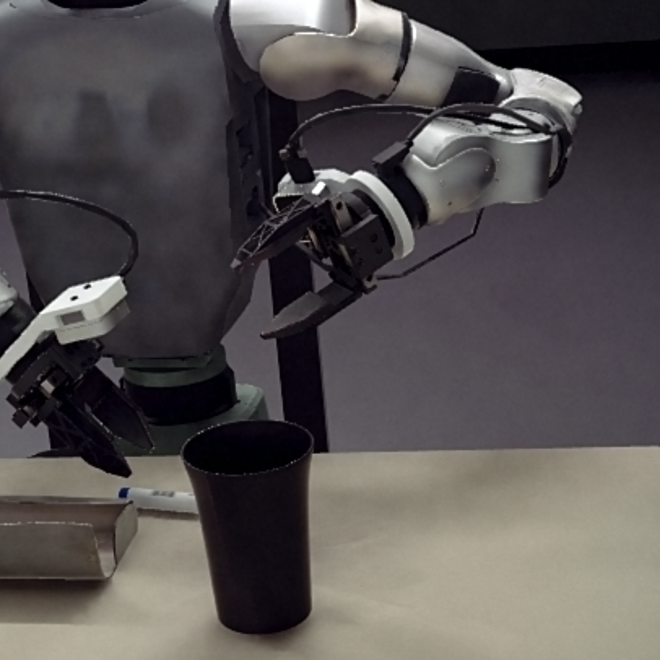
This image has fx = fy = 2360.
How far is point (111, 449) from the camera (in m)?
1.626
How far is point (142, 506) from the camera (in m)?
1.661
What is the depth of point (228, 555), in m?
1.455
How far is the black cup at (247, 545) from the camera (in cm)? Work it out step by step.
Real size ≈ 13.5 cm
Edge pixels: (247, 419), (247, 633)
Size in the image = 633 − 419 = 214 px
Depth = focal length × real size ÷ size in the image = 2360 × 13.5 ÷ 214 = 148.9 cm
